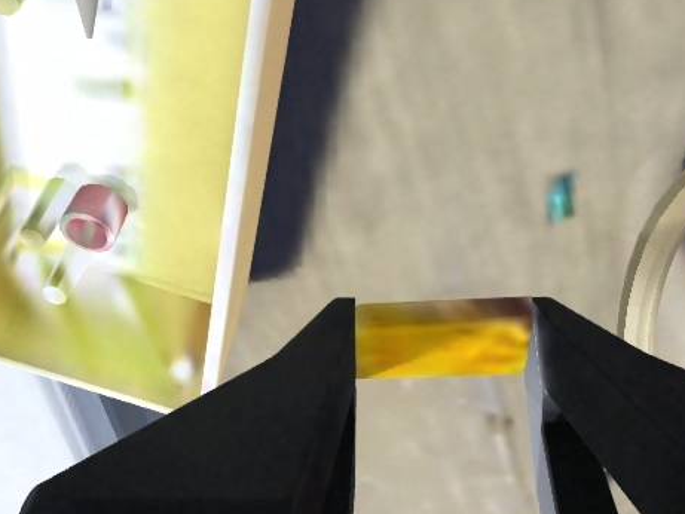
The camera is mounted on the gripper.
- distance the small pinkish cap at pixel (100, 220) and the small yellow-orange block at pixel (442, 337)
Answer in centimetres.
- Around 9.0 centimetres.
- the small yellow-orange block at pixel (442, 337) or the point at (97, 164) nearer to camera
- The small yellow-orange block at pixel (442, 337) is nearer the lens.
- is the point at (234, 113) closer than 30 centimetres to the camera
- Yes.
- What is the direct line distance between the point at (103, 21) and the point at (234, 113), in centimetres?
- I'd say 2.8 centimetres.
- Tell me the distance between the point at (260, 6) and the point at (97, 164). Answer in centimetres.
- They're about 8.2 centimetres apart.
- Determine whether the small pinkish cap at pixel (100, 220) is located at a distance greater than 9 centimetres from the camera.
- Yes.
